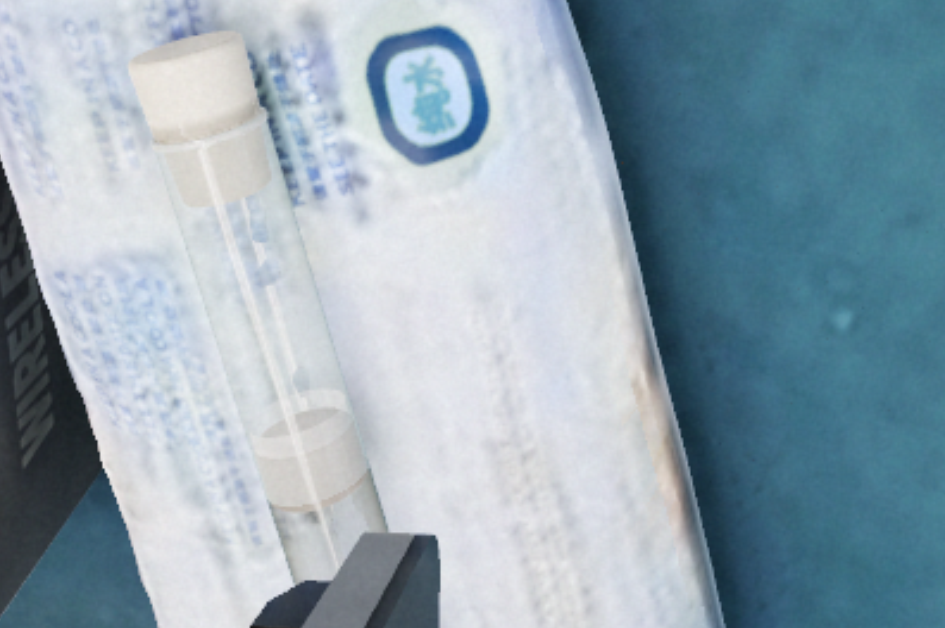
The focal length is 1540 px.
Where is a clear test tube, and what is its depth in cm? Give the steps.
Pixel: (317, 426)
Edge pixels: (224, 364), (330, 332)
Span in pixels = √((330 − 224)² + (364 − 332)²) = 111 px
Physical span ≈ 2.0 cm
Distance = focal length × physical span ÷ span in pixels = 1540 × 2.0 ÷ 111 = 27.7 cm
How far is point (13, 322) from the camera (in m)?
0.312
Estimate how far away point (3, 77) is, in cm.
29.0
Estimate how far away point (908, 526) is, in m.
0.371
